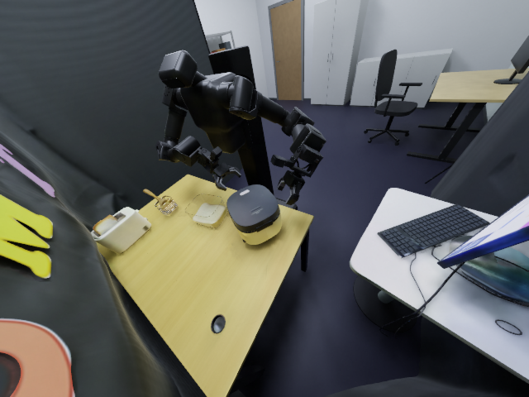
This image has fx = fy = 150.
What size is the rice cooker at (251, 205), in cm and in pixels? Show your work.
Physical size ≈ 30.2 cm
Edge pixels: (243, 187), (268, 239)
Size in the image = √((268 − 243)² + (239 − 187)²) = 58 px
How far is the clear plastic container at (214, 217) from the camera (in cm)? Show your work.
Physical size ≈ 24.3 cm
Edge pixels: (187, 205), (226, 214)
Size in the image = √((226 − 187)² + (214 − 205)²) = 40 px
Depth = focal length × physical size / size in the image = 150 × 24.3 / 40 = 91.1 cm
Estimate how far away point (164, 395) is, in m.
0.449
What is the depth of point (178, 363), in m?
0.756
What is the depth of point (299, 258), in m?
1.458
